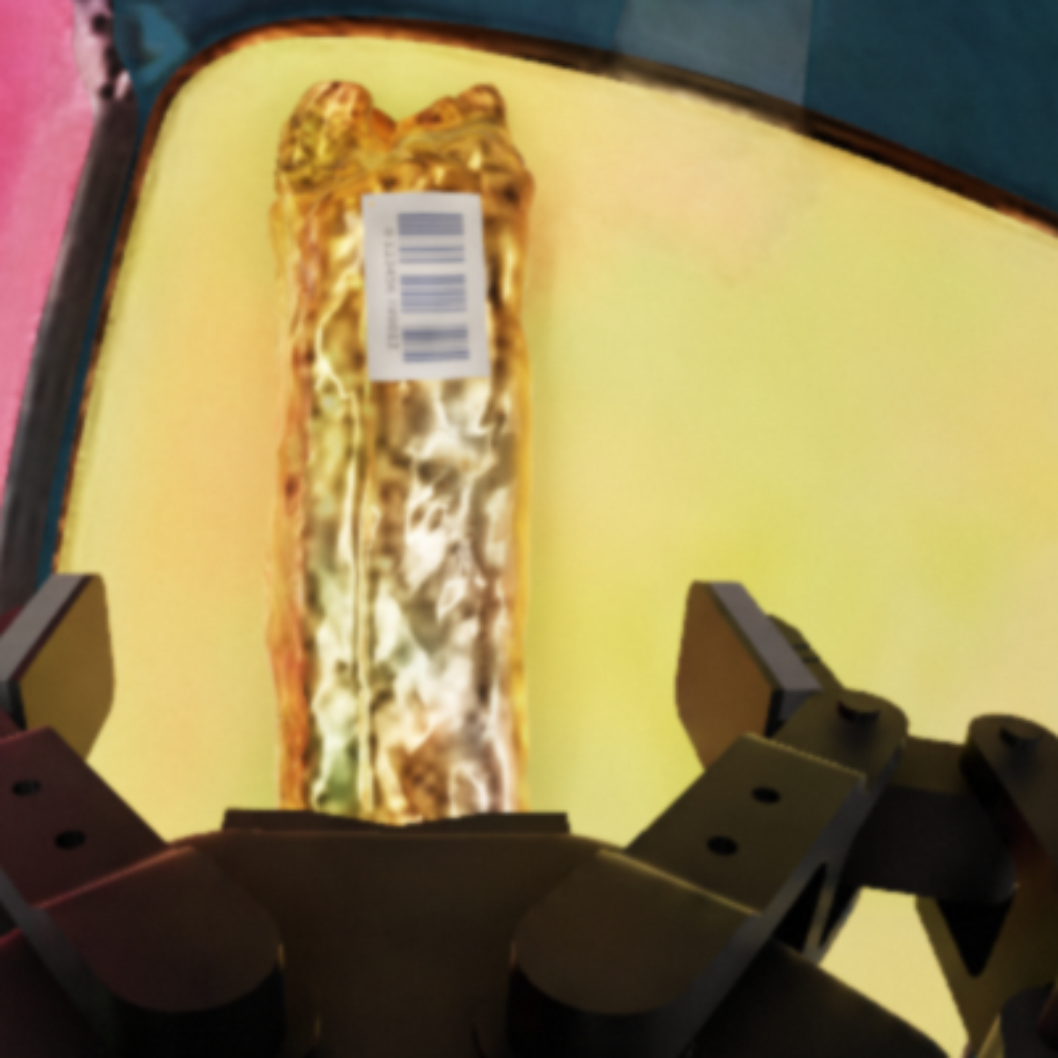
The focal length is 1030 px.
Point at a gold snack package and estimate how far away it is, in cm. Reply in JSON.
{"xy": [386, 212], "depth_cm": 19.9}
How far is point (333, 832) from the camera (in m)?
0.088
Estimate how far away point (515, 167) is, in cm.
20.8
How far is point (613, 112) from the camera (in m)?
0.241
